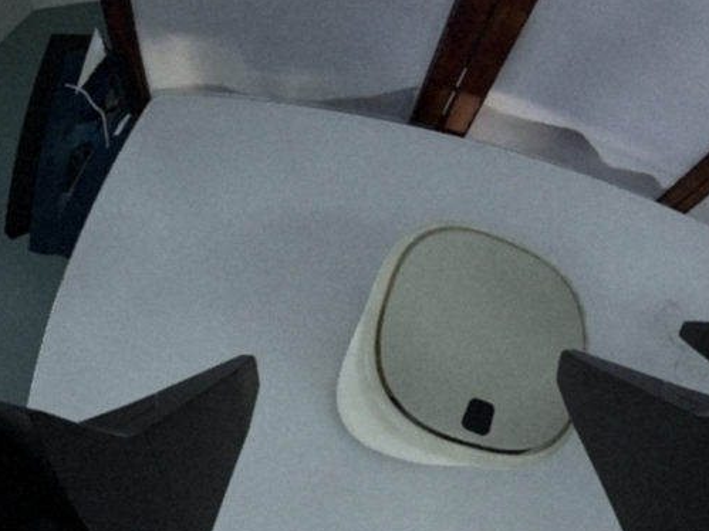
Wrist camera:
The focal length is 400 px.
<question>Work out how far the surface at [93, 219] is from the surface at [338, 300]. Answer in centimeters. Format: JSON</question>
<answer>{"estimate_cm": 25.2}</answer>
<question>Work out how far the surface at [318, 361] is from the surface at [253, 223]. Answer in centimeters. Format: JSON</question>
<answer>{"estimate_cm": 13.8}</answer>
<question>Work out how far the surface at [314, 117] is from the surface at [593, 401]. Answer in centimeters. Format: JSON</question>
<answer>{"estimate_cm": 41.6}</answer>
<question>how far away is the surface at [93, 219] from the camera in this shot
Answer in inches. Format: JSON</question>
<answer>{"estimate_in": 13.1}</answer>
